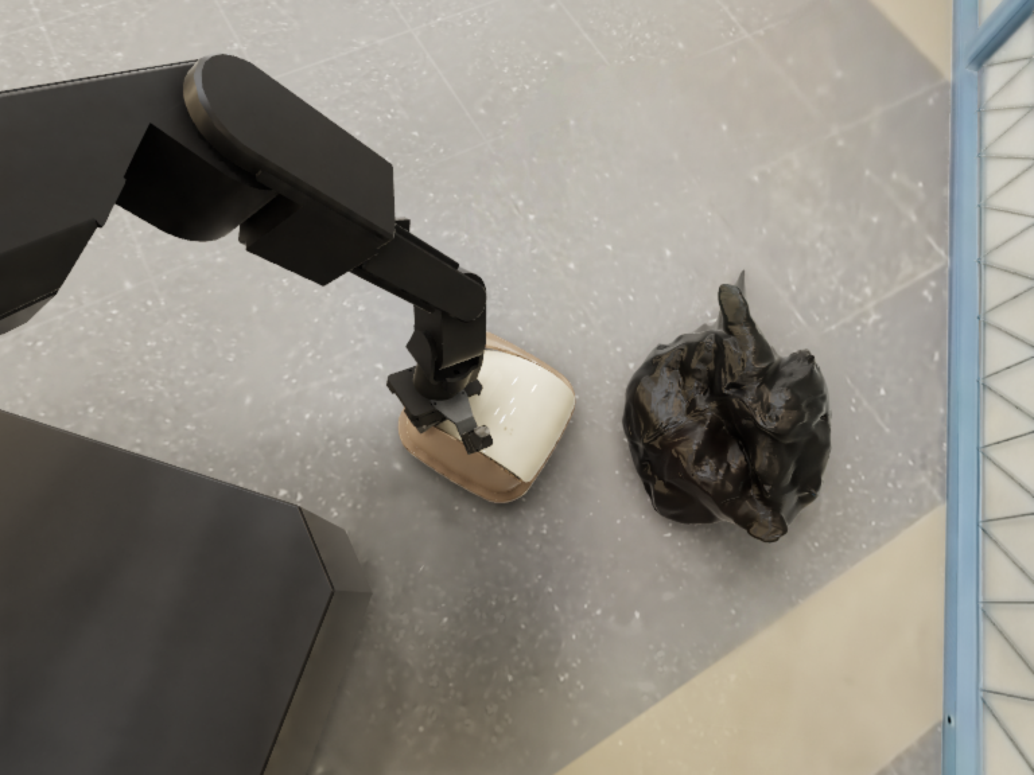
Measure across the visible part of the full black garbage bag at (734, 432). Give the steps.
Real span: about 28.2 cm
Opposite edges: (661, 343), (799, 512)
Span in the image = sqrt((799 - 661)^2 + (512 - 343)^2) = 218 px
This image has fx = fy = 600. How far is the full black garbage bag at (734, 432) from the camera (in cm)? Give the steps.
Depth = focal length * real span / span in the image = 600 * 28.2 / 218 = 77.6 cm
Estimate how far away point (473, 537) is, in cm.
80.6
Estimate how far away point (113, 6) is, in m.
1.081
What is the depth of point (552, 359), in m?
0.902
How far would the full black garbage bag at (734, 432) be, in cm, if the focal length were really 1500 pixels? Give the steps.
Depth = focal length * real span / span in the image = 1500 * 28.2 / 218 = 194.0 cm
